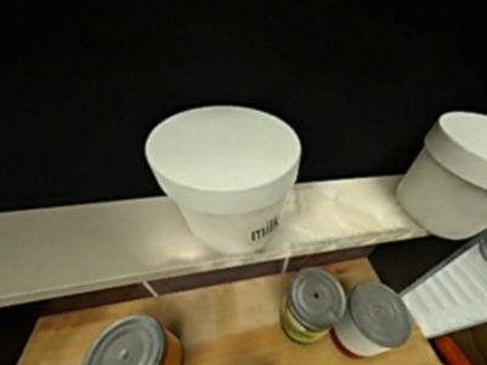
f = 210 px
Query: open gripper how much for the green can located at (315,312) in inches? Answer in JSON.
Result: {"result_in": 1.7}
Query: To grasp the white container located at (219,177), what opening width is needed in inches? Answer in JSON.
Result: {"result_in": 2.0}
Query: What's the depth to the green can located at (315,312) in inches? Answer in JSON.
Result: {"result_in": 5.8}
